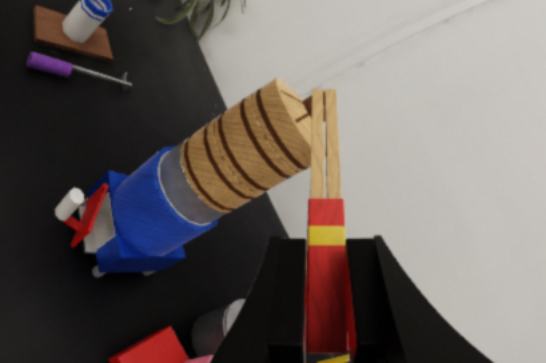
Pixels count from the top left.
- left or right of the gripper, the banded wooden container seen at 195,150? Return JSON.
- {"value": "left"}
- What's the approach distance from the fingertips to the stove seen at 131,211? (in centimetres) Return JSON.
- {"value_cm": 10.0}
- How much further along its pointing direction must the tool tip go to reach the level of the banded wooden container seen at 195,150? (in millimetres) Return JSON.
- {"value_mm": 116}
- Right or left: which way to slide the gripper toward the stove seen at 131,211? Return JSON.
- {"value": "left"}
